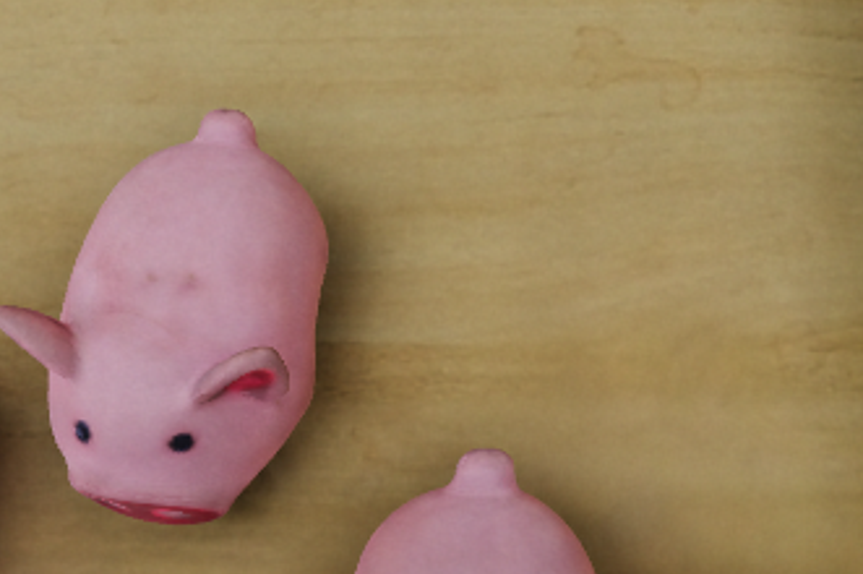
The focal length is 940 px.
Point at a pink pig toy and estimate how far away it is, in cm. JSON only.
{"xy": [202, 382], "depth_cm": 10.4}
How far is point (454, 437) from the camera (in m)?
0.129
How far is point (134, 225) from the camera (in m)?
0.113
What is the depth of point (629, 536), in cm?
12.4
